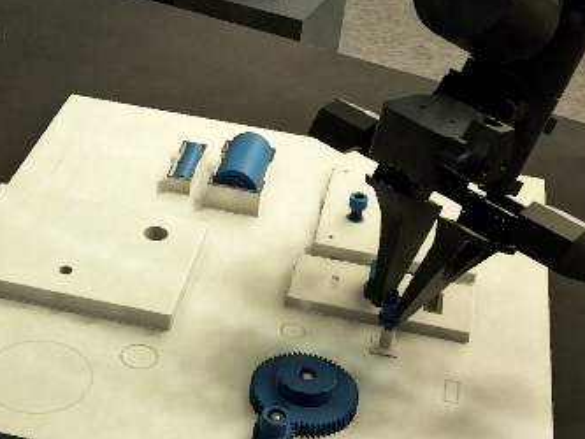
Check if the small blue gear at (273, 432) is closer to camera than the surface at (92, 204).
Yep.

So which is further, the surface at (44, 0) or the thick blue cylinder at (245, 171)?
My answer is the surface at (44, 0).

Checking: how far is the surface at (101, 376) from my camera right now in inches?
That's 26.7 inches.

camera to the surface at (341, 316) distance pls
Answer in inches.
It's roughly 29.6 inches from the lens.

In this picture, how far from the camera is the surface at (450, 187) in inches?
Around 26.9 inches.

